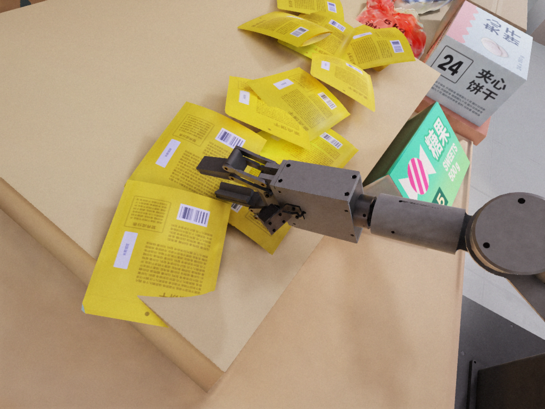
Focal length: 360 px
camera-to-spot at (455, 179) distance (m): 1.024
the spot at (128, 310) z-depth (m): 0.447
the spot at (419, 250) depth (m): 0.862
spatial distance the spot at (455, 179) to the spot at (128, 310) (m): 0.933
nearer item, the spot at (484, 78) vs the spot at (346, 289): spot at (346, 289)
the spot at (171, 117) z distance from camera (m): 0.638
the spot at (112, 406) depth estimate (m): 0.532
